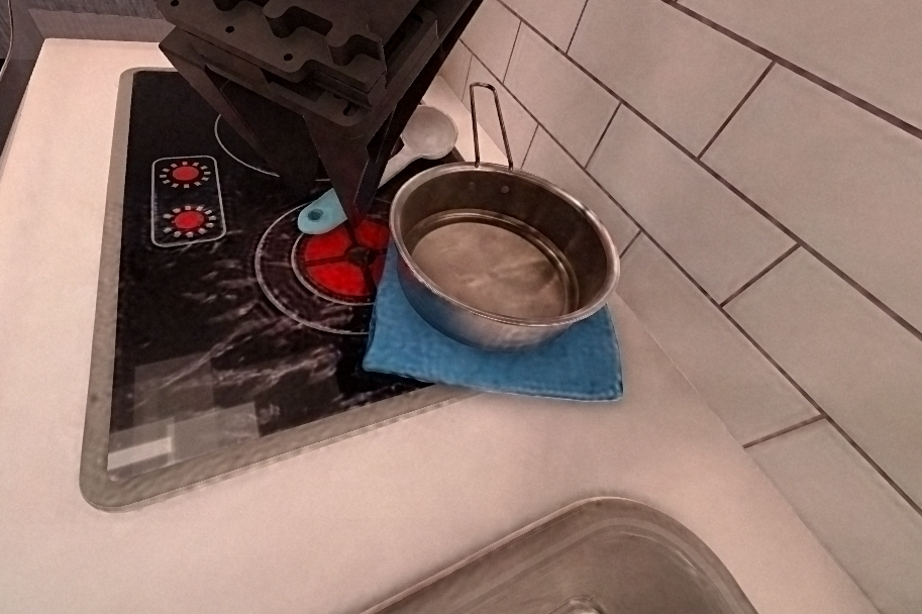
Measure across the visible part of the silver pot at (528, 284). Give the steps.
True span ~ 9.5 cm
Edges: (430, 168), (563, 334)
Span in pixels = sqrt((563 - 430)**2 + (334 - 168)**2) = 213 px
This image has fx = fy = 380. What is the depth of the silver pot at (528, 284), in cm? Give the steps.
Depth = focal length * true span / span in pixels = 380 * 9.5 / 213 = 16.9 cm
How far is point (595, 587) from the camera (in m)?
0.164
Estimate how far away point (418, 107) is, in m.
0.242
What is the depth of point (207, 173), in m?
0.199
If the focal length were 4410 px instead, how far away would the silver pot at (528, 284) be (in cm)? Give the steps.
Depth = focal length * true span / span in pixels = 4410 * 9.5 / 213 = 196.7 cm
